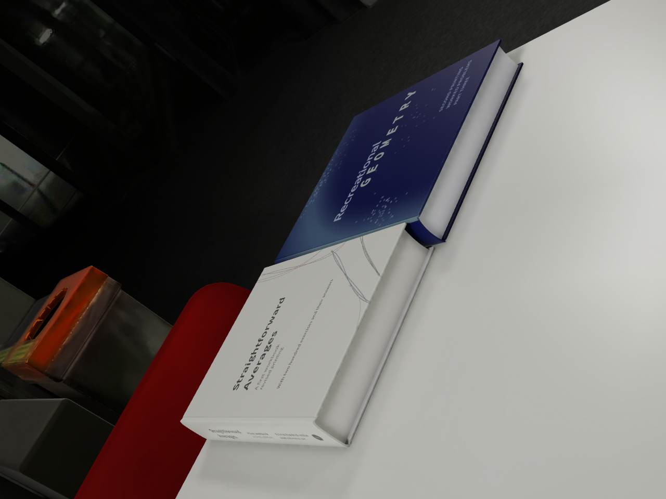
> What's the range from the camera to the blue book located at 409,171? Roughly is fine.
0.68 metres.
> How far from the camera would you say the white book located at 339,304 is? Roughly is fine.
0.63 metres.
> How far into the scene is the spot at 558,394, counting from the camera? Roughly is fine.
0.43 metres.
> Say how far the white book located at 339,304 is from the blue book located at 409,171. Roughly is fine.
0.14 metres.
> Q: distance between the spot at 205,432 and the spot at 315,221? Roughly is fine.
0.23 metres.
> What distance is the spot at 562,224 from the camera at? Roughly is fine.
0.53 metres.
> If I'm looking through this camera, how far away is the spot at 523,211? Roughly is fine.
0.57 metres.
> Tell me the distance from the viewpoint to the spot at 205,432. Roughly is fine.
0.72 metres.
